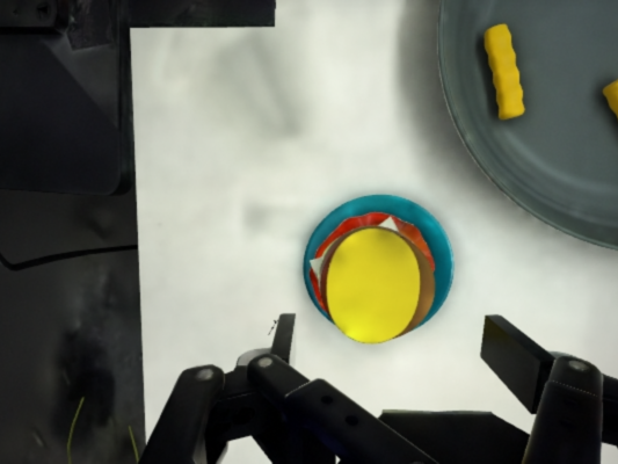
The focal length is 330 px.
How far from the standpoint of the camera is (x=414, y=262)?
0.189 meters

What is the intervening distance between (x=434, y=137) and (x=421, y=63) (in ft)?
0.157

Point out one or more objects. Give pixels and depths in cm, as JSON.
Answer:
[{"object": "toy burger patty", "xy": [424, 278], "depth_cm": 19.3}, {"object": "yellow disc", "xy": [376, 314], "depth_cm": 19.6}]

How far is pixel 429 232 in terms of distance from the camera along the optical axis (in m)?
0.219

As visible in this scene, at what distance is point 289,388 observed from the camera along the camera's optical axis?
0.311ft

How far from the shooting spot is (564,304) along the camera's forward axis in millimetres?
224

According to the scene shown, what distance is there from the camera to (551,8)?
19.7cm

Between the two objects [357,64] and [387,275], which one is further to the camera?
[357,64]

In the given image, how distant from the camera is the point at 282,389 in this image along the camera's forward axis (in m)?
0.094

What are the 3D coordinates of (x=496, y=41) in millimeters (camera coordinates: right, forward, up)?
(108, 192, 110)

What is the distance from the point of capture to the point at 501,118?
20.3 cm

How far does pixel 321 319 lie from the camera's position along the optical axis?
24.6 cm

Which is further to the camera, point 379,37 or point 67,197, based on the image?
point 67,197

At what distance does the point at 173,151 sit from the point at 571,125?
0.262 meters

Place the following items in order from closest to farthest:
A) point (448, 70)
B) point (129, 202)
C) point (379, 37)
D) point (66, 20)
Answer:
point (448, 70) → point (379, 37) → point (66, 20) → point (129, 202)

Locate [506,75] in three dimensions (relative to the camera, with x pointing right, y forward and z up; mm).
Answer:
(114, 194, 90)

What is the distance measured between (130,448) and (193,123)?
137.0 centimetres

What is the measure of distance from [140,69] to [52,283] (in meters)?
1.198
